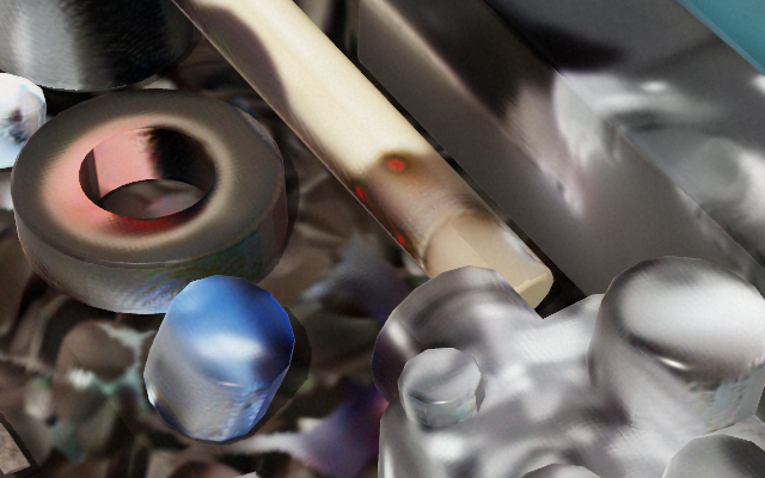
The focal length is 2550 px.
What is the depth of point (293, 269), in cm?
63.2
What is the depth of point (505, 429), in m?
0.530
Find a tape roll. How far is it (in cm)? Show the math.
Position in the image: (196, 128)
Edge pixels: (14, 213), (285, 188)
Span in pixels = √((285 − 14)² + (213 − 188)²) = 272 px
Physical span ≈ 6.6 cm
Distance from the camera = focal length × physical span ÷ span in pixels = 2550 × 6.6 ÷ 272 = 61.9 cm
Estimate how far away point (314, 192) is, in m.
0.650
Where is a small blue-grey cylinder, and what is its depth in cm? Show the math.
Position in the image: (230, 357)
Edge pixels: (181, 431), (255, 284)
Span in pixels = √((255 − 181)² + (431 − 284)²) = 165 px
Physical span ≈ 3.9 cm
Distance from the camera = focal length × physical span ÷ span in pixels = 2550 × 3.9 ÷ 165 = 60.3 cm
